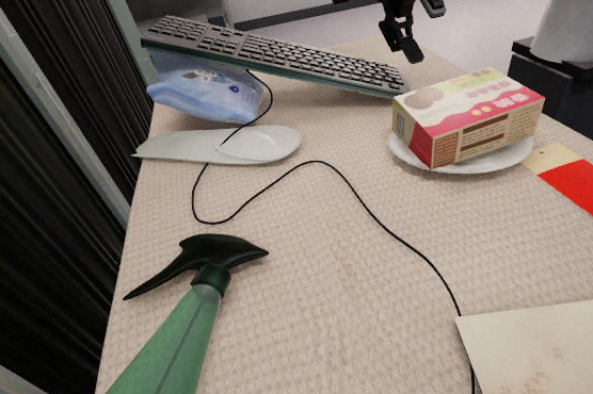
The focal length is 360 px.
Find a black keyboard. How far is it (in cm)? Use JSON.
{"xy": [286, 56], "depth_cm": 59.3}
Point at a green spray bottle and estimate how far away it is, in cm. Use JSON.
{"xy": [161, 392], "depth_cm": 23.4}
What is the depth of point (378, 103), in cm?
60.9
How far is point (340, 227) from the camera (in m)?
0.40
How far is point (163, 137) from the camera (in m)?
0.58
